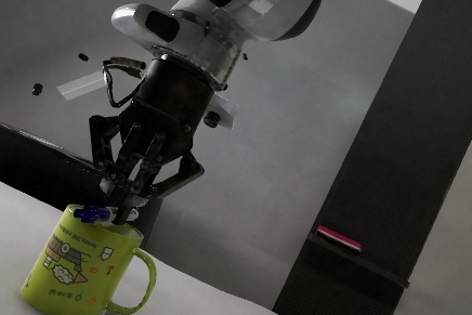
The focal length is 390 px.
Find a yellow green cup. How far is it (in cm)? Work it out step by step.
Location: (103, 259)
Edges: (44, 245), (146, 302)
Span in the image = sqrt((146 - 44)**2 + (302 - 245)**2) = 117 px
True span ~ 11.6 cm
Depth = focal length * true span / span in the image = 390 * 11.6 / 117 = 38.7 cm
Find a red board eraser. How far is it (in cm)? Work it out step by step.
Location: (320, 230)
Edges: (317, 229), (360, 251)
Span in the image = sqrt((360 - 317)**2 + (251 - 229)**2) = 48 px
True span ~ 13.4 cm
Depth = focal length * true span / span in the image = 390 * 13.4 / 48 = 108.9 cm
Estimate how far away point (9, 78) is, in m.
1.155
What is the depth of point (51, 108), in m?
1.151
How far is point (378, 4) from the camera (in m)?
1.219
